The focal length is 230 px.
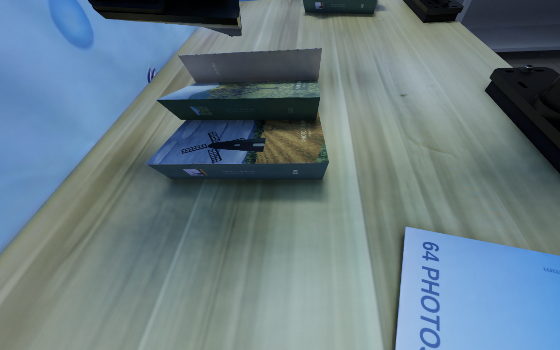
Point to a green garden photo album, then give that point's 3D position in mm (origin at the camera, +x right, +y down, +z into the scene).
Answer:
(261, 99), at (-20, -78, 235)

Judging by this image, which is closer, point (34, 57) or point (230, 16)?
point (230, 16)

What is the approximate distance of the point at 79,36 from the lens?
274mm

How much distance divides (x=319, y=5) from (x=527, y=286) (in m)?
0.664

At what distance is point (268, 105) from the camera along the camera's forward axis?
0.244 meters

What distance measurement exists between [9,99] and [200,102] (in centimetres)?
17.7

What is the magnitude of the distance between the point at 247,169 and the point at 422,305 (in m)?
0.174

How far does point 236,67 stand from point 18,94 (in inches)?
8.86

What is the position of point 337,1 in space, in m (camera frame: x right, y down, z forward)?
(0.137, -0.422, 0.558)

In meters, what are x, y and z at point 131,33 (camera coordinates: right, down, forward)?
(-0.248, -0.235, 0.366)

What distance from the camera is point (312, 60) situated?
0.909 ft

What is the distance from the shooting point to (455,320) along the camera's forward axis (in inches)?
5.87

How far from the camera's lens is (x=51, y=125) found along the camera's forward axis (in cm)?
24.9

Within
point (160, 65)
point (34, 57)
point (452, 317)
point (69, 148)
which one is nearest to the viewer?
point (452, 317)

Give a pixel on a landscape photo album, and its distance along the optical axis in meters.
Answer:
[264, 149], 0.226 meters

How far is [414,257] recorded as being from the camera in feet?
0.590

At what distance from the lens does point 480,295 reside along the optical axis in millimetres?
155

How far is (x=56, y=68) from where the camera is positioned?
0.809 feet

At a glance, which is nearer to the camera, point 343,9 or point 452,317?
point 452,317
